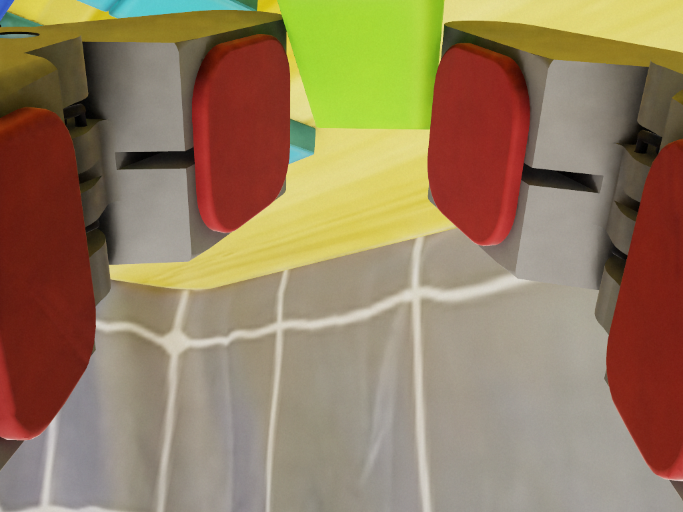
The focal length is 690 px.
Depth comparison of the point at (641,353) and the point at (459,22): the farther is the point at (459,22).
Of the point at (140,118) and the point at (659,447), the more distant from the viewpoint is the point at (140,118).
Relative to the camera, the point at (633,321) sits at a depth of 0.073 m.
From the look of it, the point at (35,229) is 0.065 m from the camera.
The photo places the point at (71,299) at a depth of 0.074 m.
